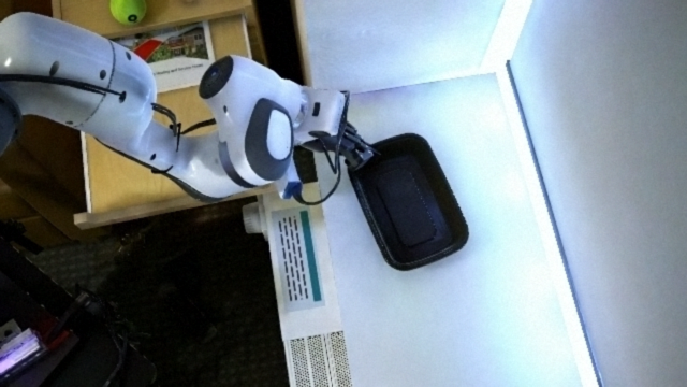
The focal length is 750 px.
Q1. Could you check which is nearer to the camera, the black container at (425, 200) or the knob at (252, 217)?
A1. black container

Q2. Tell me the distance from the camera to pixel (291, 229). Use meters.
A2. 1.45

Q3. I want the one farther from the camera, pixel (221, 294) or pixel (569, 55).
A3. pixel (221, 294)

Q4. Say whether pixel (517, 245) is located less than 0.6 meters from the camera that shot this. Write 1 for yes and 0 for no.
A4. 0

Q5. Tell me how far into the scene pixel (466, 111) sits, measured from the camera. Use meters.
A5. 1.35

